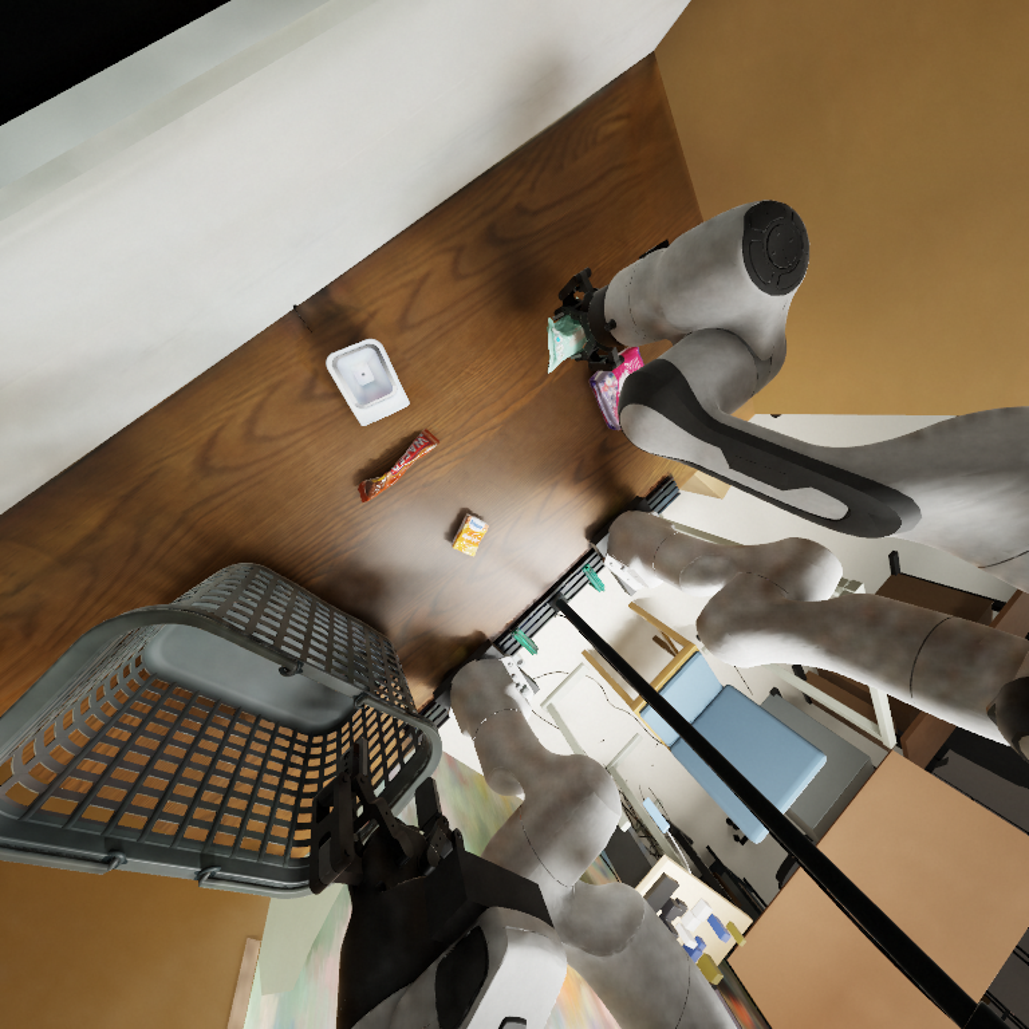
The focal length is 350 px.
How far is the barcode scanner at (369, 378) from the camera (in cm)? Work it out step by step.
True size ≈ 8.9 cm
Endpoints: (341, 393), (393, 367)
Apparent size = √((393 − 341)² + (393 − 367)²) = 58 px
Distance from the camera = focal length × true size ÷ apparent size = 350 × 8.9 ÷ 58 = 53.7 cm
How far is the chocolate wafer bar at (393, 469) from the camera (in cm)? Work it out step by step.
True size ≈ 17.2 cm
Endpoints: (360, 497), (434, 436)
Apparent size = √((434 − 360)² + (497 − 436)²) = 96 px
Distance from the camera = focal length × true size ÷ apparent size = 350 × 17.2 ÷ 96 = 62.7 cm
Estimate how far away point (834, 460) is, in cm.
26.4
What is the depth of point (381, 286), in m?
0.576
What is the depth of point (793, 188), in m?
0.622
